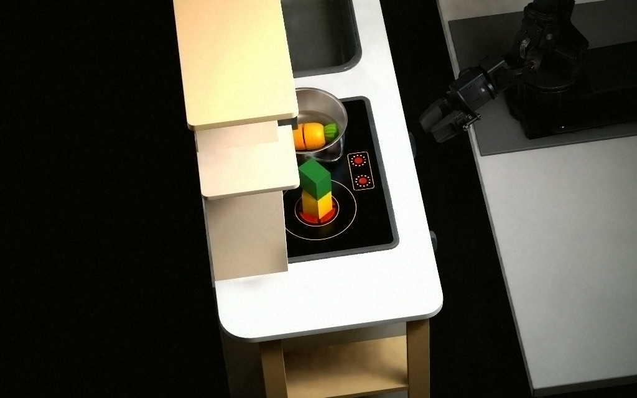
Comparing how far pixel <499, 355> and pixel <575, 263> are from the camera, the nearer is pixel <575, 263>.
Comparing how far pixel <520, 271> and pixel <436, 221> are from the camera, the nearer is pixel <520, 271>.
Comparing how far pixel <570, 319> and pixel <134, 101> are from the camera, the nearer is pixel <570, 319>.
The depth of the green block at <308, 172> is 2.5 m.
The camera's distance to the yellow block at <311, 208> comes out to 2.5 m.
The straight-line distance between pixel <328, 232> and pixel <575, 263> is 0.4 m.
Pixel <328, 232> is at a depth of 2.5 m.
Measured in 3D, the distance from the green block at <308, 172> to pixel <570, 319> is 0.4 m.
